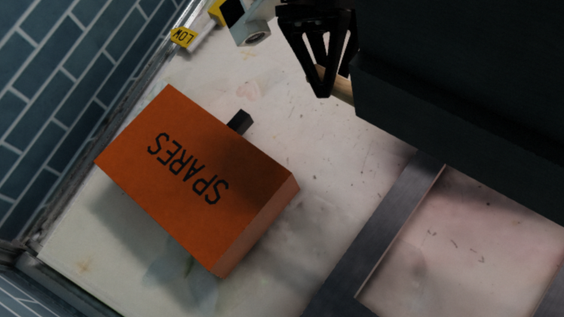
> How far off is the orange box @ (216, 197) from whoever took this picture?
51.6 centimeters
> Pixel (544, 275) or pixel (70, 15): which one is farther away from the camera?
pixel (70, 15)
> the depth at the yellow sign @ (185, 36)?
68.4 centimeters
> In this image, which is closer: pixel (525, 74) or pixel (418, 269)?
pixel (525, 74)
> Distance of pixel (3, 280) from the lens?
58.1 centimeters
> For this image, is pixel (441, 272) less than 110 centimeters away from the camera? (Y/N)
Y
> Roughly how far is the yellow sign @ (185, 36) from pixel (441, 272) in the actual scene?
48.5 centimeters
